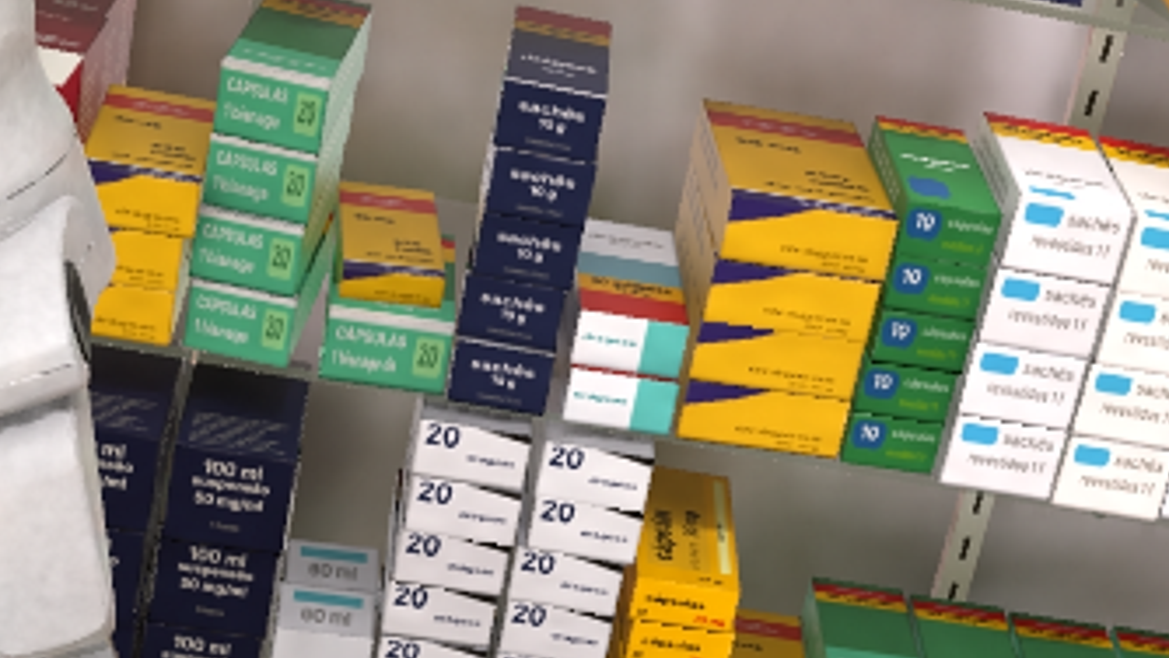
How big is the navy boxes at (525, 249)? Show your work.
True size ~ 19.7 cm
Edge pixels: (496, 409), (568, 14)
Size in pixels = sqrt((568 - 496)**2 + (409 - 14)**2) = 402 px
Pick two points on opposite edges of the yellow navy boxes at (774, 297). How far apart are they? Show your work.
True size ~ 17.7 cm
Edge pixels: (751, 447), (804, 116)
Size in pixels = sqrt((804 - 751)**2 + (447 - 116)**2) = 335 px
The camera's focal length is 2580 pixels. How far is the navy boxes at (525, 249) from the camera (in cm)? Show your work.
Depth = focal length * true size / size in pixels = 2580 * 19.7 / 402 = 126.4 cm
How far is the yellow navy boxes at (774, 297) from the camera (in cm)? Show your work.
Depth = focal length * true size / size in pixels = 2580 * 17.7 / 335 = 136.3 cm
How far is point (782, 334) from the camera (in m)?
1.248
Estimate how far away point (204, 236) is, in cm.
121.1
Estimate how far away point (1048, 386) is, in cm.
126.6
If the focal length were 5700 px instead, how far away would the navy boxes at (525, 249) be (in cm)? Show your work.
Depth = focal length * true size / size in pixels = 5700 * 19.7 / 402 = 279.3 cm
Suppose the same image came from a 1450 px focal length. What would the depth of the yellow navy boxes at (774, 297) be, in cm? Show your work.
Depth = focal length * true size / size in pixels = 1450 * 17.7 / 335 = 76.6 cm
